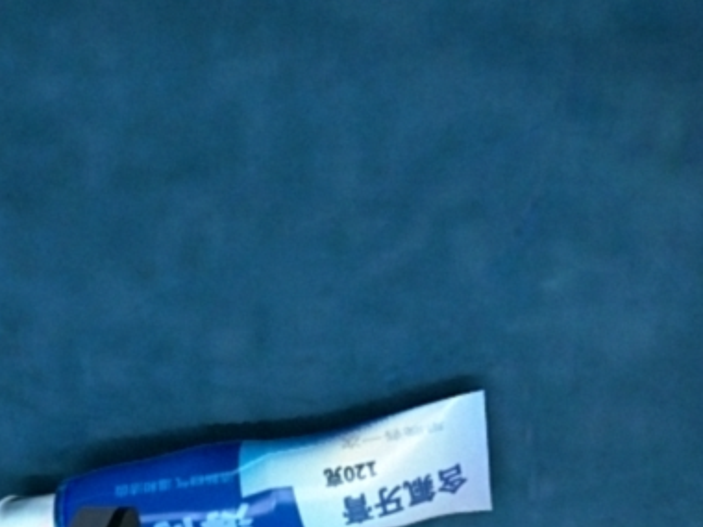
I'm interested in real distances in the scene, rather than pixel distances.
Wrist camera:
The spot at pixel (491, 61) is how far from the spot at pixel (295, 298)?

~0.116 m

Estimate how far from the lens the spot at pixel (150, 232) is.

~0.359 m

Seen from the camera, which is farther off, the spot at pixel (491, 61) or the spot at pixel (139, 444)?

The spot at pixel (139, 444)

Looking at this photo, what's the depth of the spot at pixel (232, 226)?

~0.355 m

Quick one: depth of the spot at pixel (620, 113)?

~0.323 m

